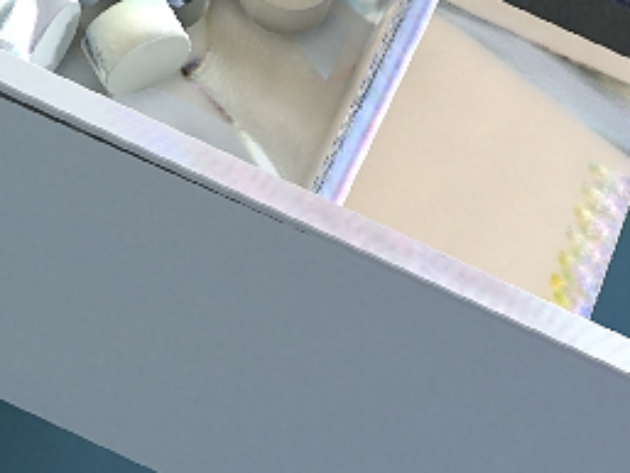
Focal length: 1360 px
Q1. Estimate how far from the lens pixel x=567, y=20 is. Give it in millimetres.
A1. 813 mm.

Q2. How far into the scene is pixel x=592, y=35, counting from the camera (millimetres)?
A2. 815 mm.

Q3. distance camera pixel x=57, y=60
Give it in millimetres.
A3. 747 mm.

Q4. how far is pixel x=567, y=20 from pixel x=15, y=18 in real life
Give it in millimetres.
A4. 327 mm.

